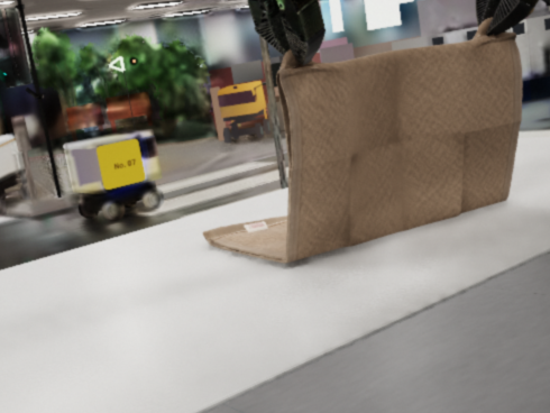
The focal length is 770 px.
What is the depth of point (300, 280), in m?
0.778
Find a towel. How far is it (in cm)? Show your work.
Location: (348, 181)
Edges: (348, 59), (376, 239)
Apparent span = sqrt((376 - 348)^2 + (239 - 59)^2) = 182 px
Actual span ≈ 20.6 cm
Depth = focal length * actual span / apparent span = 770 * 20.6 / 182 = 87.2 cm
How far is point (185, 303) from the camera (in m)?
0.762
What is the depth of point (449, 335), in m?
2.657
